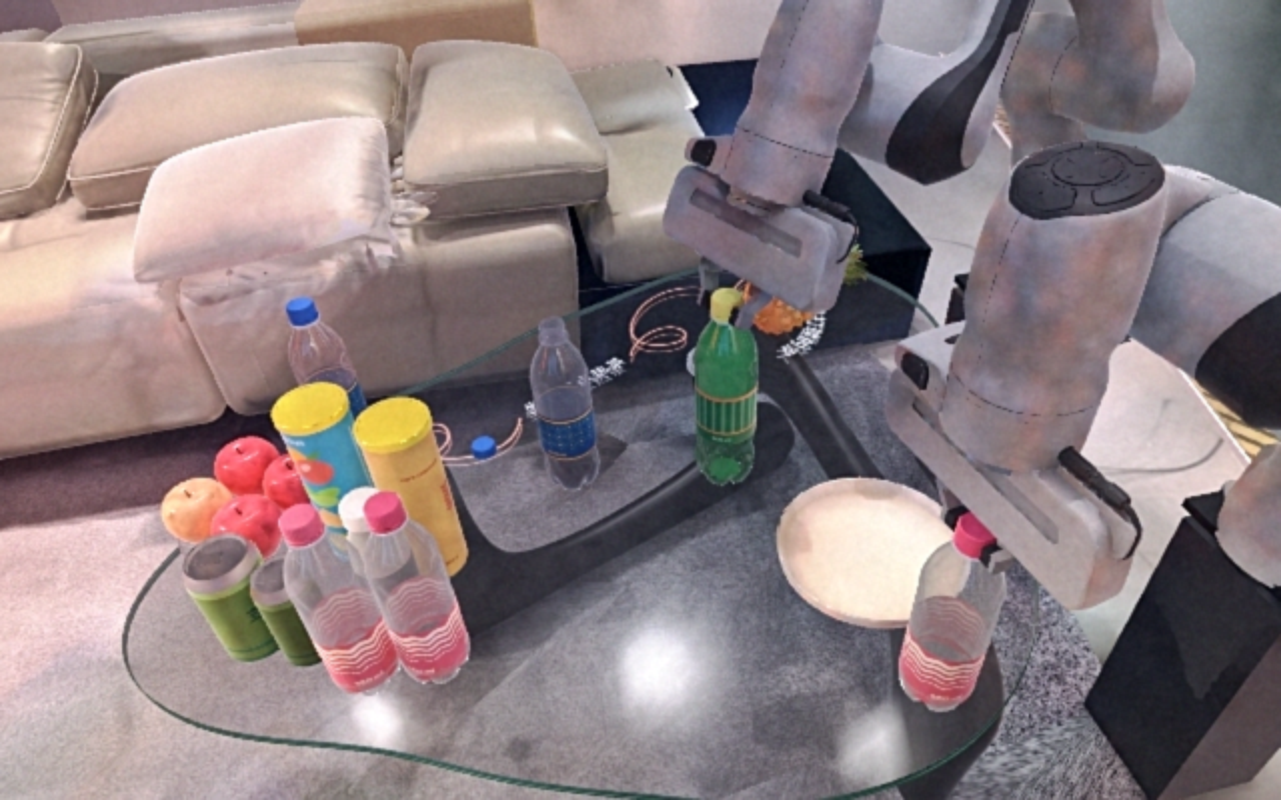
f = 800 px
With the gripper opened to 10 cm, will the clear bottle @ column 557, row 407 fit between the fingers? yep
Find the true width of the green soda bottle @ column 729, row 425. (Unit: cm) 6.1 cm
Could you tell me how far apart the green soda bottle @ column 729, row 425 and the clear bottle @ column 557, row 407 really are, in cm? 18.5 cm
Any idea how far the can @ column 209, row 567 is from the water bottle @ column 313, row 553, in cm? 16.0 cm
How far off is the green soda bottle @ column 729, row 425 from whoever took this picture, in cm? 81.5 cm
